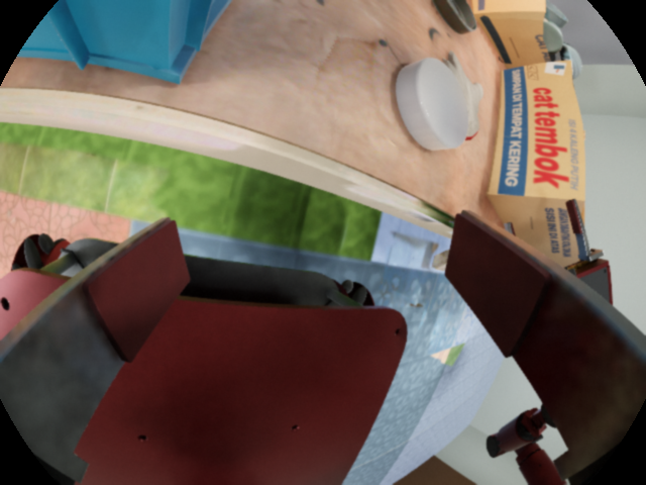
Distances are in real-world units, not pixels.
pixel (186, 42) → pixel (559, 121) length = 567 mm
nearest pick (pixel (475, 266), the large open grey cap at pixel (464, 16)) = pixel (475, 266)
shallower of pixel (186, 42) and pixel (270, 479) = pixel (186, 42)
